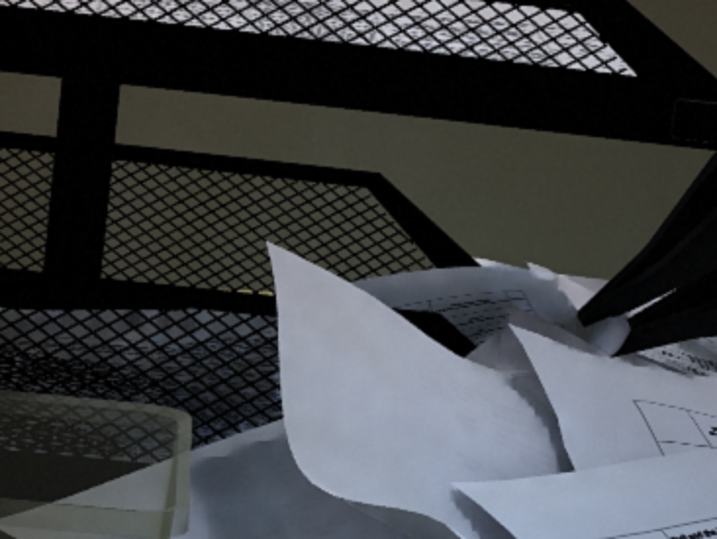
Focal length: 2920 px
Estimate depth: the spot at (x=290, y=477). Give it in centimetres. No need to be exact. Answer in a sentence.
The depth of the spot at (x=290, y=477) is 75 cm.
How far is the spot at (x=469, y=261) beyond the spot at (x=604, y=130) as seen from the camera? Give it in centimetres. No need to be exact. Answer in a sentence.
Along the viewing axis, the spot at (x=469, y=261) lies beyond the spot at (x=604, y=130) by 25 cm.
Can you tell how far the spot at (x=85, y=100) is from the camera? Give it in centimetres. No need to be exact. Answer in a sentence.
The spot at (x=85, y=100) sits 81 cm from the camera.
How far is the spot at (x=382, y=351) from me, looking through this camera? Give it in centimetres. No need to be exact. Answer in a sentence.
The spot at (x=382, y=351) is at a depth of 75 cm.
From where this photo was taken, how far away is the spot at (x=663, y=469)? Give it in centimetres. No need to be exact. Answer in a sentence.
The photo places the spot at (x=663, y=469) at a depth of 77 cm.
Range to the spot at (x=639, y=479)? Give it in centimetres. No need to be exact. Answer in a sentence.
Measured from the camera, the spot at (x=639, y=479) is 76 cm away.
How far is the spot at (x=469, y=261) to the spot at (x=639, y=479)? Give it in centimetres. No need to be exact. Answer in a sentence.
As the crow flies, the spot at (x=469, y=261) to the spot at (x=639, y=479) is 32 cm.
